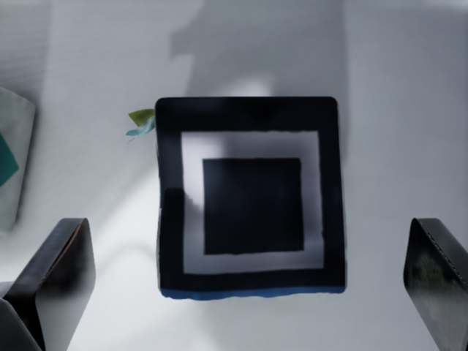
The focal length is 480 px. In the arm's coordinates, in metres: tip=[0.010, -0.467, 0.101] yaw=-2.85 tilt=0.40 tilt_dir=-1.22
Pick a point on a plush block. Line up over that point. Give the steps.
Plush block: at (275, 230)
Spot straight below the gripper: (248, 212)
Error right in the picture ≈ 0.010 m
Error up in the picture ≈ -0.007 m
Picture right, in the arm's axes = (cos(yaw), sin(yaw)) = (cos(-2.85), sin(-2.85)) = (-0.958, -0.287)
Picture up, in the arm's axes = (-sin(yaw), cos(yaw)) = (0.287, -0.958)
Move = error right × picture right + error up × picture up = 0.010 × (-0.958, -0.287) + (-0.007) × (0.287, -0.958) = (-0.012, 0.004) m
New position = tip + move = (0.010, -0.467) + (-0.012, 0.004) = (-0.002, -0.463) m
Distance to move = √((-0.012)² + 0.004²) = 0.013 m
Lined up before the move (within 0.02 m)? 0.013 < 0.02, so yes
